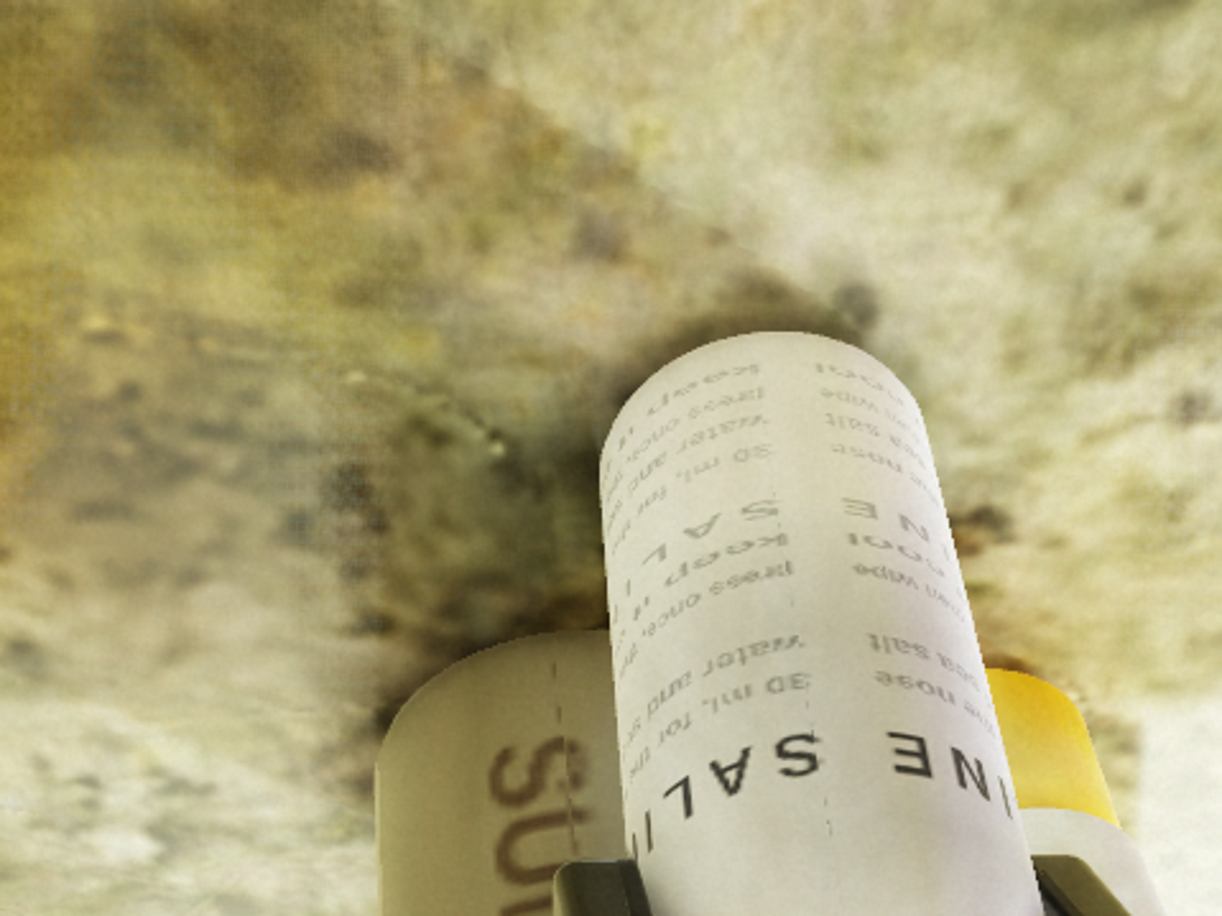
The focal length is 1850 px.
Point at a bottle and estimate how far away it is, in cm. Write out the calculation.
Pixel: (776, 506)
Edges: (622, 788), (991, 697)
Size in the image = √((991 − 622)² + (788 − 697)²) = 380 px
True size ≈ 3.3 cm
Distance = focal length × true size / size in the image = 1850 × 3.3 / 380 = 16.1 cm
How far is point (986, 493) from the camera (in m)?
0.209
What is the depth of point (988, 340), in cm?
19.2
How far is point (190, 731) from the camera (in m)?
0.238
